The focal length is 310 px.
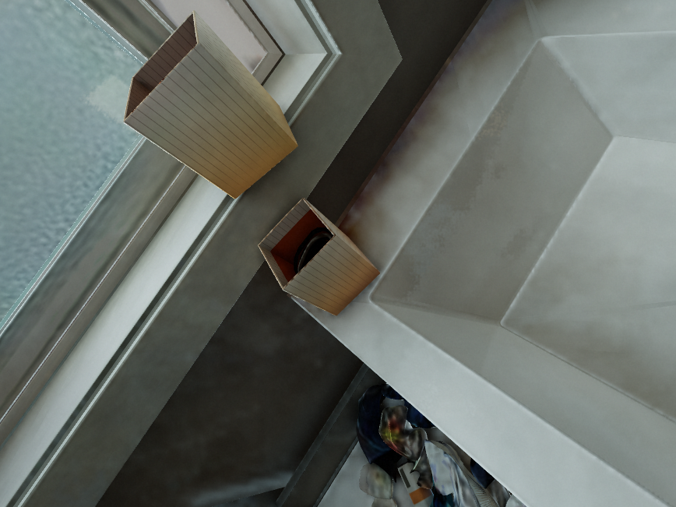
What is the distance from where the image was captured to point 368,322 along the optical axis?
0.976 ft

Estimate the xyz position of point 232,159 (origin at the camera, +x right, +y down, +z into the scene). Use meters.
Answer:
(-0.078, -0.071, 0.240)

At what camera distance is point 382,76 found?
318mm

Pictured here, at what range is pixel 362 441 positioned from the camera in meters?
0.474

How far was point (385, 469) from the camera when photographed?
46.0 centimetres

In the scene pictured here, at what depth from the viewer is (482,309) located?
34.3 cm

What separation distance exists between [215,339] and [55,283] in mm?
146

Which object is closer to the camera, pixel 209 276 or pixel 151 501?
pixel 209 276

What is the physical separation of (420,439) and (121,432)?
0.353 meters

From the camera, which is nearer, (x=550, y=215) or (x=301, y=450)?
(x=550, y=215)

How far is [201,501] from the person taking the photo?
413mm

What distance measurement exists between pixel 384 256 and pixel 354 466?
0.384 m

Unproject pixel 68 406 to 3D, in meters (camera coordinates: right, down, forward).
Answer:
(-0.227, 0.130, 0.274)

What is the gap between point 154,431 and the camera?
12.66 inches

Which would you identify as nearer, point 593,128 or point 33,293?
point 33,293

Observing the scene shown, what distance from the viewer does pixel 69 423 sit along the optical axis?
26.9 centimetres

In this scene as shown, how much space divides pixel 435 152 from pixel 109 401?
387 millimetres
